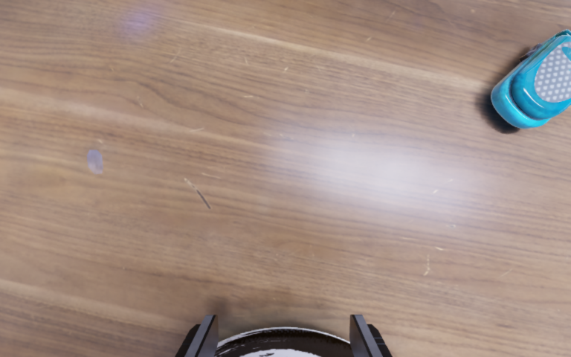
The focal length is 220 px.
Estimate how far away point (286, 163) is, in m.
0.22
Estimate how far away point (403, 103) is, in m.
0.22
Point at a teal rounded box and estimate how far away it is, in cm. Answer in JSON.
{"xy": [544, 66], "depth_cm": 19.1}
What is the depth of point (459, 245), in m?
0.21
